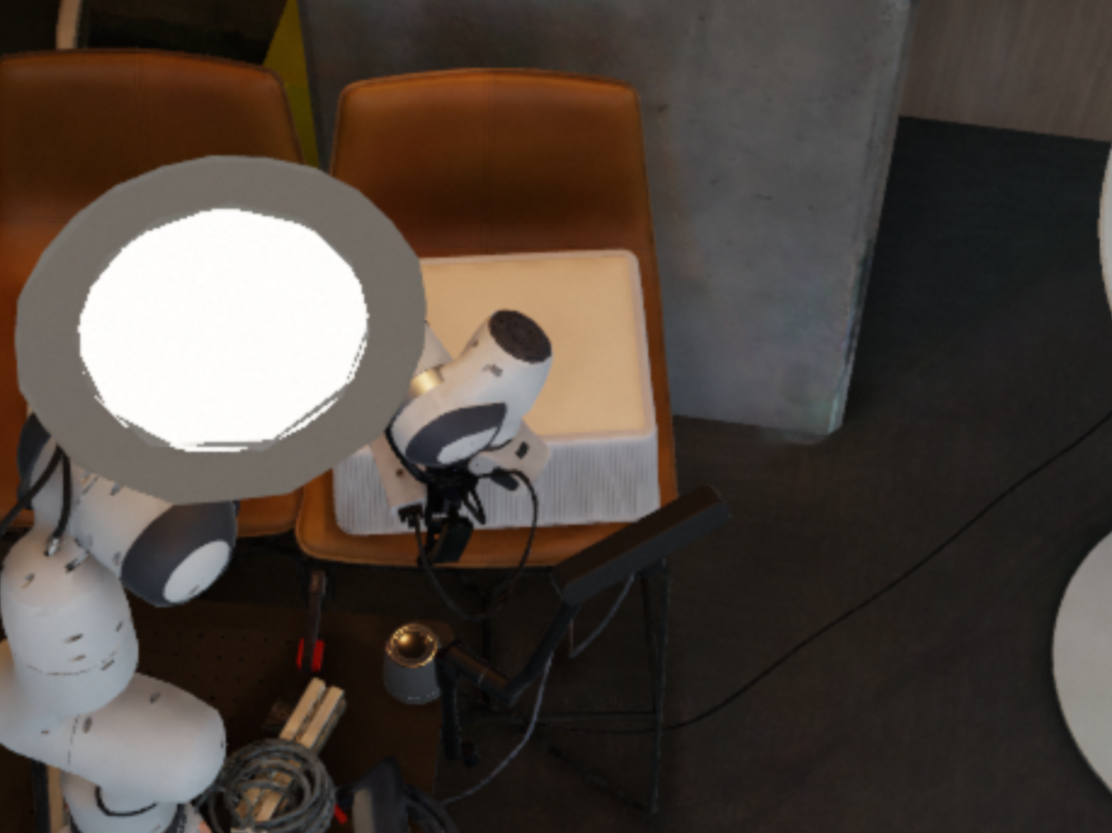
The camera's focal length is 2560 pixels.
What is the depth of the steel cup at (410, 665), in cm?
299.7
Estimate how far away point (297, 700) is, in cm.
284.9
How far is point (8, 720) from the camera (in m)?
2.39
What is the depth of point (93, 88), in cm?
305.7
